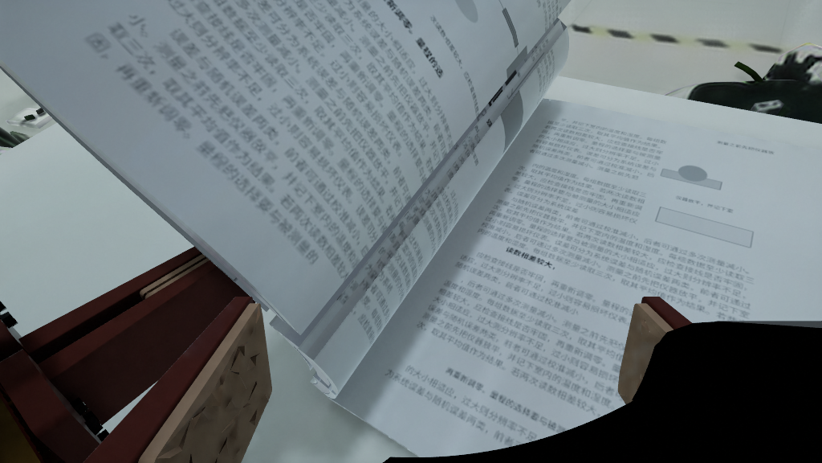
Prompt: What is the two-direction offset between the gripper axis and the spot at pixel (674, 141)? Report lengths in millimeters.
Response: Needs 164mm to the right and 14mm up to point at the spot at pixel (674, 141).

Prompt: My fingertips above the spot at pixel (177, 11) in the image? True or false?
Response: False.

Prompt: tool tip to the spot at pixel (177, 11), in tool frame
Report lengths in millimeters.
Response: Move the gripper 71mm to the left, 70mm up and 53mm forward.

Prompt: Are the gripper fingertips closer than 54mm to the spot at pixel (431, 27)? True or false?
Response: false

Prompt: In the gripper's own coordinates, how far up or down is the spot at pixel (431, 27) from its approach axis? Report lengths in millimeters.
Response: The up/down offset of the spot at pixel (431, 27) from the tool axis, in the gripper frame, is 72mm up.

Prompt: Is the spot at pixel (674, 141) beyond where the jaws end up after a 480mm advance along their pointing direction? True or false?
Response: false

